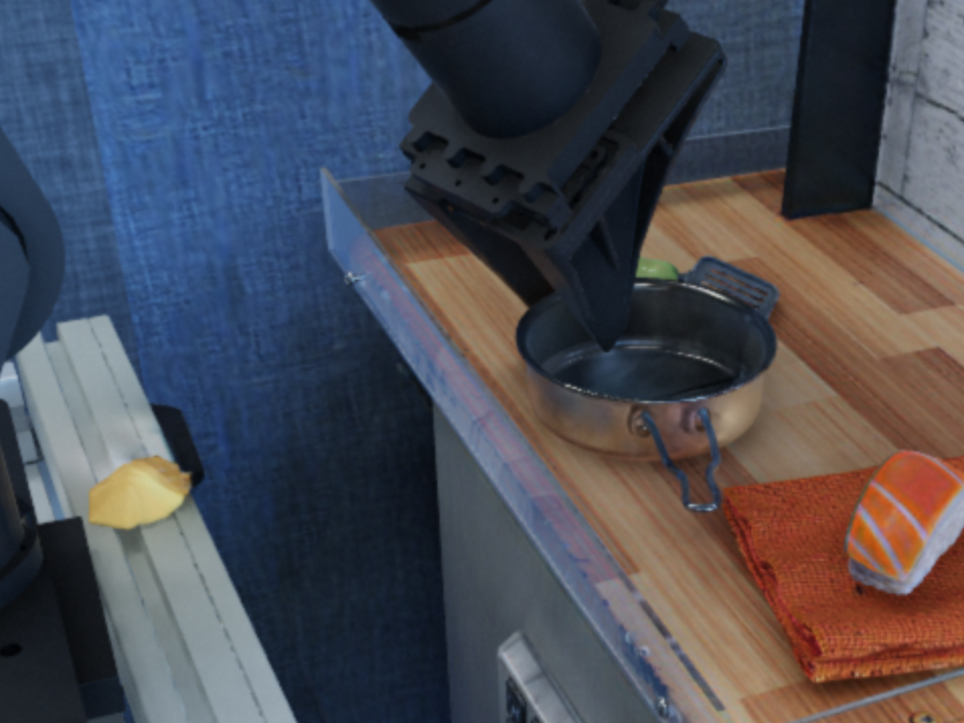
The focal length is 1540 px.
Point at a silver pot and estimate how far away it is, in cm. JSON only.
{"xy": [699, 377], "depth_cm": 62.0}
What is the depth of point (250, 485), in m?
0.845
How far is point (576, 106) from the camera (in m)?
0.527
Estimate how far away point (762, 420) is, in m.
0.597
